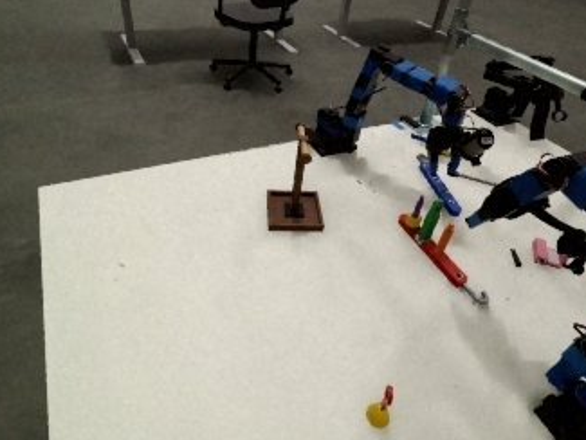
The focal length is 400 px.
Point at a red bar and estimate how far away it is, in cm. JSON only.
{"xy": [428, 247], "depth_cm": 69.3}
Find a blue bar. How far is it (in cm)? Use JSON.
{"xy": [435, 183], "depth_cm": 85.1}
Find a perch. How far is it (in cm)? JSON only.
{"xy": [293, 202], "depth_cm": 72.4}
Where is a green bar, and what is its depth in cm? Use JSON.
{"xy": [435, 211], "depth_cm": 66.7}
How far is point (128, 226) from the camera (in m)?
0.680
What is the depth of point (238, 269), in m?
0.631
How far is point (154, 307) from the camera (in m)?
0.562
